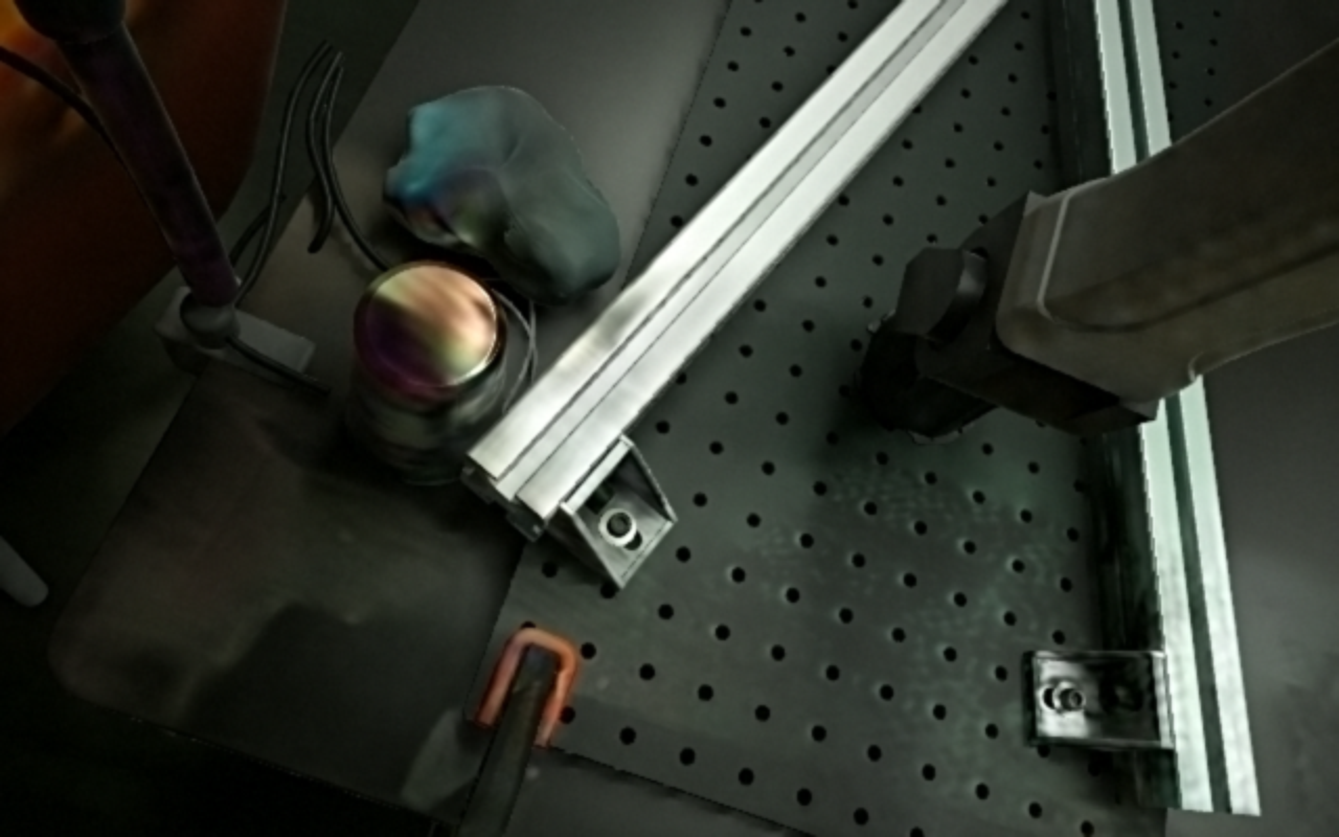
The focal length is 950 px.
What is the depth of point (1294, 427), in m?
0.525
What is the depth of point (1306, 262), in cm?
22.2
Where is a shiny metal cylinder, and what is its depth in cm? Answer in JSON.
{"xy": [427, 409], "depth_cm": 32.4}
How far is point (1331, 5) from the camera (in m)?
0.660
